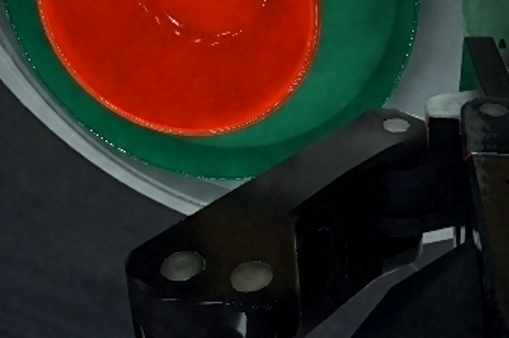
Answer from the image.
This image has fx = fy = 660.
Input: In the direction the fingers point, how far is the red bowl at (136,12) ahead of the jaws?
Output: ~12.5 cm
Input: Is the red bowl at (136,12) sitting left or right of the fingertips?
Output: Left
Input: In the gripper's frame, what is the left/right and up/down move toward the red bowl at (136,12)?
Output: Left 13.5 cm; down 3.0 cm
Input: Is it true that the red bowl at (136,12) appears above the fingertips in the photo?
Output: Yes
